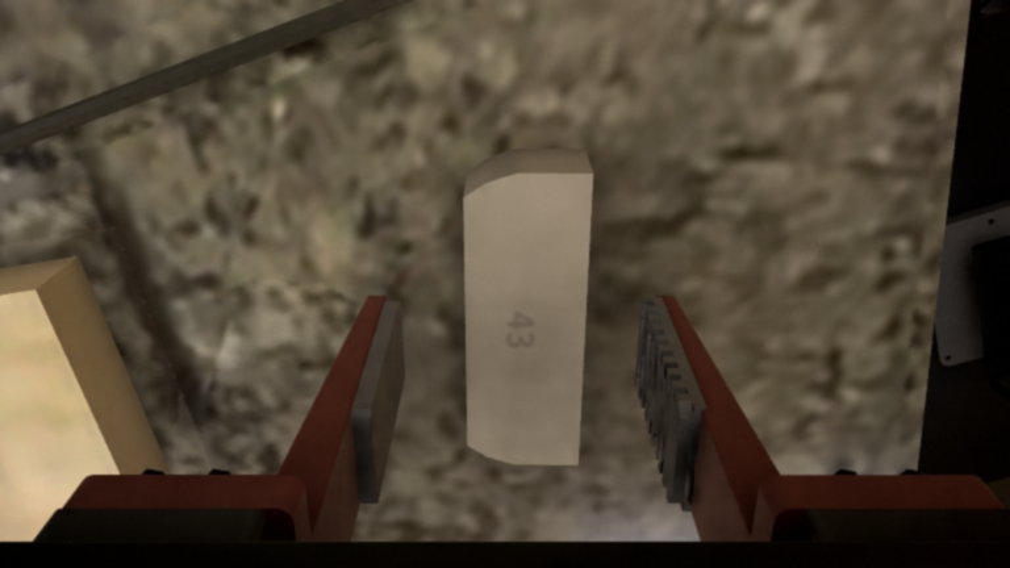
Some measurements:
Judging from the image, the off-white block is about seven centimetres long.
